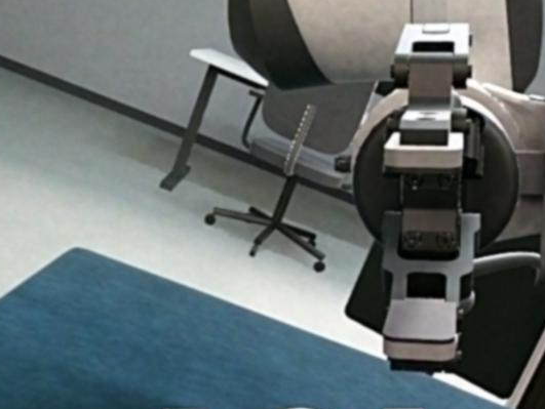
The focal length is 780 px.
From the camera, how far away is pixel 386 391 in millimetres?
695

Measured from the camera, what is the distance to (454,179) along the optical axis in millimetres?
284

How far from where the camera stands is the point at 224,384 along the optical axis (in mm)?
593

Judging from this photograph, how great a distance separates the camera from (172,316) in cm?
68.6

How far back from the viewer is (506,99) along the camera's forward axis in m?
0.37

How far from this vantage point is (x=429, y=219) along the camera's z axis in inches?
11.40

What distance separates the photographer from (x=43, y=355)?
0.54 metres
